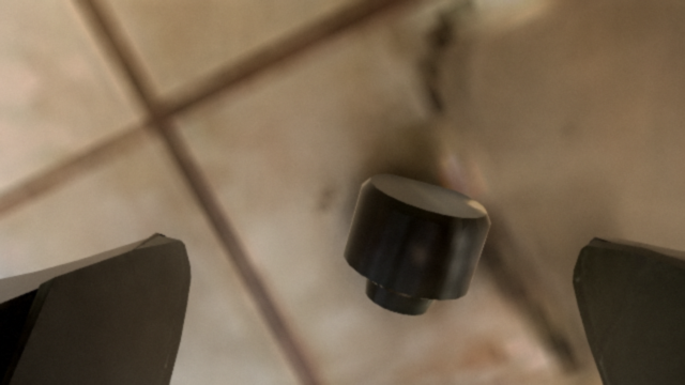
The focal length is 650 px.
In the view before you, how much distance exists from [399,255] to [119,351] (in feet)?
0.218

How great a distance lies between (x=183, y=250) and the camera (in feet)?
0.408

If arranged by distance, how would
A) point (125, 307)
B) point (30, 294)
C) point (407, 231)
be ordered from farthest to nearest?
point (407, 231)
point (125, 307)
point (30, 294)

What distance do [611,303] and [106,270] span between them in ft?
0.264

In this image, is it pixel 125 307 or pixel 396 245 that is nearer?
pixel 125 307

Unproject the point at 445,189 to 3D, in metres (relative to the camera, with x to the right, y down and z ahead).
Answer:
(0.025, -0.001, 0.161)

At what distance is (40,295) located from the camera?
2.79 inches

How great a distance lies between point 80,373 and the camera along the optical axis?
78 millimetres

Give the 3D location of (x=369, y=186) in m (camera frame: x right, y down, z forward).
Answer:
(0.006, -0.001, 0.148)

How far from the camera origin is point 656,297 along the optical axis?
0.093m

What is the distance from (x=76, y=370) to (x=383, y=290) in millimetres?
84

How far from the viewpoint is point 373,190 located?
0.477 ft

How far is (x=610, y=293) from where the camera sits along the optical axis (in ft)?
0.361

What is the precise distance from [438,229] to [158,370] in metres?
0.062

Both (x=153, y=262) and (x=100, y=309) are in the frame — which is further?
(x=153, y=262)

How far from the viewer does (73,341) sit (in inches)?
2.98

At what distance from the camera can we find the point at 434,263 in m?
0.140
